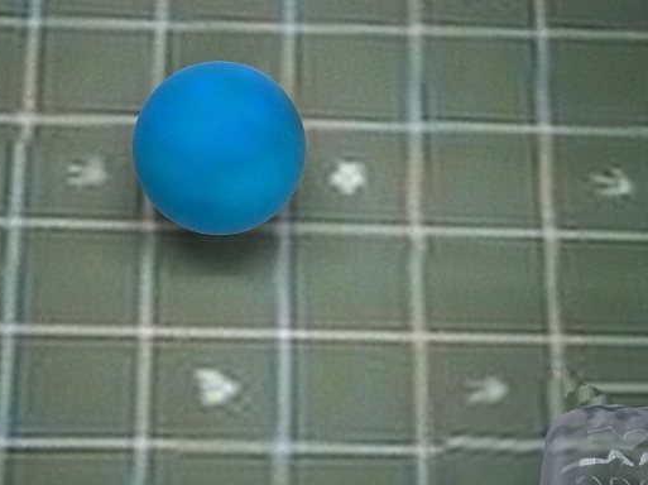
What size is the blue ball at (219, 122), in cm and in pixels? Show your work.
Real span ≈ 6.3 cm
Opposite edges: (219, 60), (219, 234)
Apparent span = 234 − 60 = 174 px
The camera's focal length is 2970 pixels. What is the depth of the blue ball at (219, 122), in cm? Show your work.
Distance from the camera = focal length × real span ÷ apparent span = 2970 × 6.3 ÷ 174 = 107.5 cm
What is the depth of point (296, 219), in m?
1.109
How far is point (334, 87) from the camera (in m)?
1.146
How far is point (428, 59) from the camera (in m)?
1.155
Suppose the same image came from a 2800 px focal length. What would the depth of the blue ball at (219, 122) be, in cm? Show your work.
Distance from the camera = focal length × real span ÷ apparent span = 2800 × 6.3 ÷ 174 = 101.4 cm
